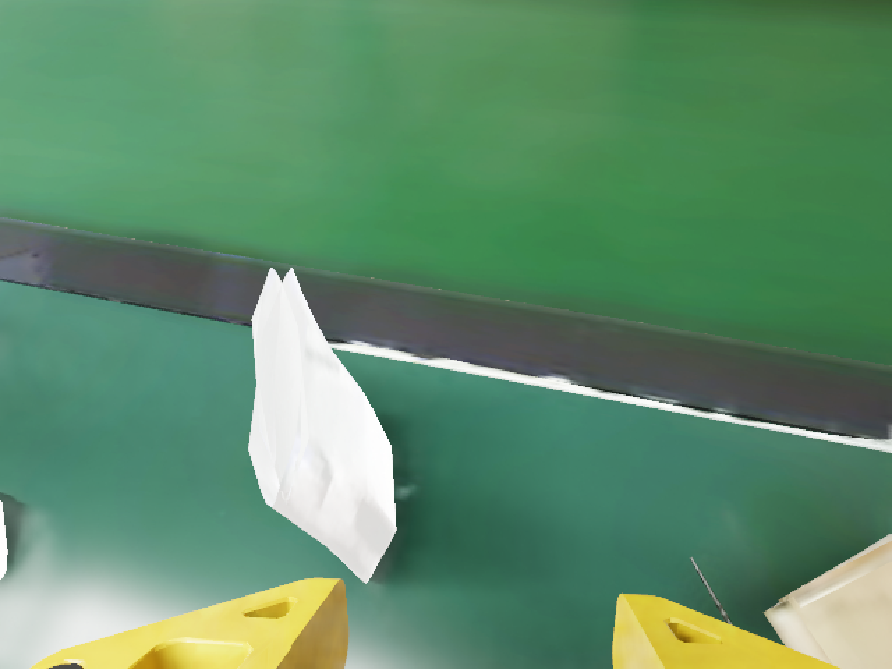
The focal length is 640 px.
how much do we translate the arm in the plane at right angles to the fingers to target the spot at (569, 13)
(in m) Reply in plain English.
=> In the plane at right angles to the fingers, the tool must move to align with the spot at (569, 13) by 0.041 m to the right and 0.102 m up.
With 0.03 m more along my pointing direction, would I still be short of the white packet @ (301, 429)? True or false?
=> true
Gripper frame: the spot at (169, 159)'s up/down offset from the tool axis (m)? Reply in plain English.
=> Viewed through the wrist-mounted camera, the spot at (169, 159) is displaced vertically from the gripper's boresight by 0.026 m up.
fingertips to the spot at (710, 116) under 0.2 m? True or false?
=> false
Along the gripper's axis, how far is the spot at (569, 13) ahead of the jaws (m)? Reply in plain English.
=> Measured along the approach axis, the fingertips are short of the spot at (569, 13) by 0.354 m.
